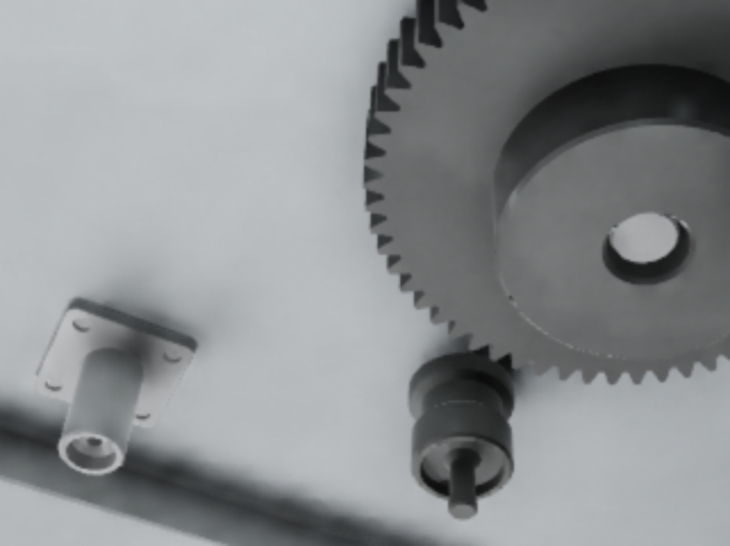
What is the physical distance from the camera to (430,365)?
7.39 inches

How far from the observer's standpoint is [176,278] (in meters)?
0.182

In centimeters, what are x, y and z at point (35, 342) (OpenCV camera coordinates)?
(-4.4, 0.9, 19.0)

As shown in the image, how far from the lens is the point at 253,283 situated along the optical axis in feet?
0.596

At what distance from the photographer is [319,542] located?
212 millimetres

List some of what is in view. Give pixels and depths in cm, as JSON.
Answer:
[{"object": "large grey gear", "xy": [599, 39], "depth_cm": 14.4}, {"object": "grooved cylinder", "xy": [446, 440], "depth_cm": 17.7}]

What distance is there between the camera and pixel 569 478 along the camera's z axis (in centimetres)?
20.4

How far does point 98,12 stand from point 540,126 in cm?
5.1

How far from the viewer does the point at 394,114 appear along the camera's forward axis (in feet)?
0.497

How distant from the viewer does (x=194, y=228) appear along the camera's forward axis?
0.578 feet

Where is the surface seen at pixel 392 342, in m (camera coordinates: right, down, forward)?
(0.004, 0.009, 0.187)

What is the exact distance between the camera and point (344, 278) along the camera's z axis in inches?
7.11
